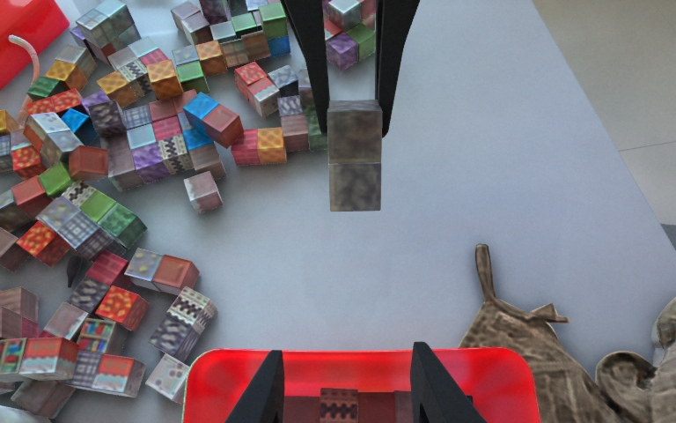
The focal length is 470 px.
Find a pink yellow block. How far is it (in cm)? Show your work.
Position in the image: (257, 145)
Edges: (230, 148), (285, 144)
Apparent size = sqrt((285 - 230)**2 + (148 - 144)**2) = 55 px
Physical size ~ 4.2 cm
Depth = focal length * physical size / apparent size = 470 * 4.2 / 55 = 35.9 cm
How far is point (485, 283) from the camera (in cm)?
31.9
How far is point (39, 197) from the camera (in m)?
0.342
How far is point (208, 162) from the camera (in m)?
0.354
